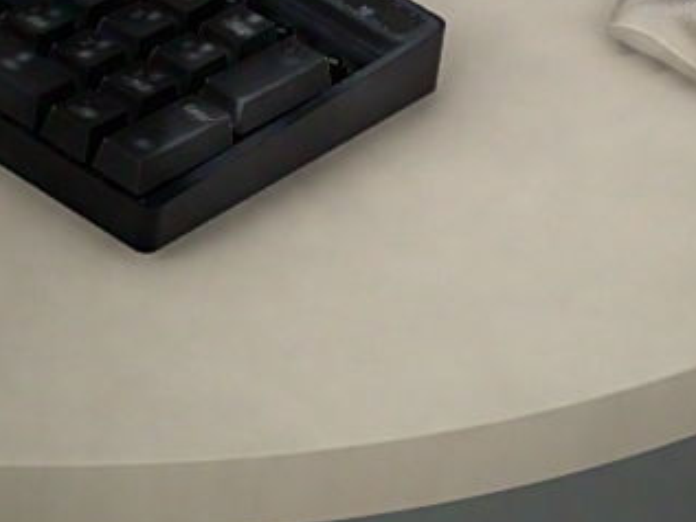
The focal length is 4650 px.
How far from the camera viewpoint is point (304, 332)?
1.203 metres

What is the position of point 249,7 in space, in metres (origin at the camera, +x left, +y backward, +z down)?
(0.028, -1.297, -0.071)

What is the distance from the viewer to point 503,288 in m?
1.228

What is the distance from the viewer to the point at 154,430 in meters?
1.163

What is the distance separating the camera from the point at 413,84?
1.287 metres

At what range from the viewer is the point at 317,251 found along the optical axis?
1.232 metres

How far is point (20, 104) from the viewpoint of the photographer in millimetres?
1234

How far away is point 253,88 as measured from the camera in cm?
124.1

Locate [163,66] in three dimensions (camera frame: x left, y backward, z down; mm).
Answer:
(50, -1250, -52)

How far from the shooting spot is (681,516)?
2.336 meters

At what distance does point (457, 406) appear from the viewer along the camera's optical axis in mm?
1185
